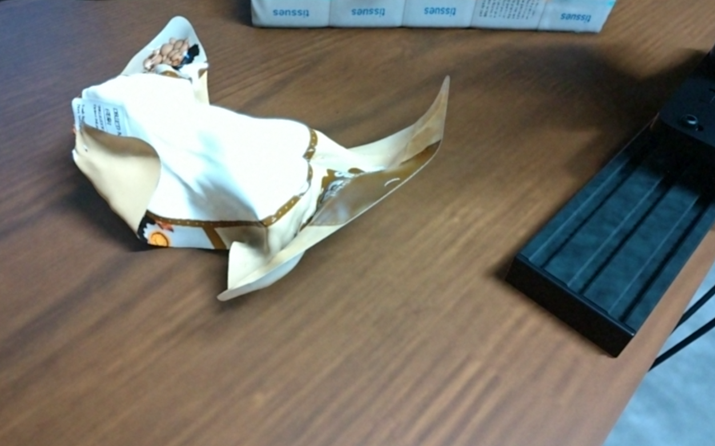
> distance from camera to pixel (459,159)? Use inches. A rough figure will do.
roughly 13 in
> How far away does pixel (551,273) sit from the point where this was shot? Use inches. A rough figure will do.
roughly 10 in
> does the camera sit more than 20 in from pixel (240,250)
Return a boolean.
false
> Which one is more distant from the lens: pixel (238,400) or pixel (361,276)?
pixel (361,276)
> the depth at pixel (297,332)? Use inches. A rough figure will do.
roughly 10 in
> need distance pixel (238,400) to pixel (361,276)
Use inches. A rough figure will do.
roughly 3 in
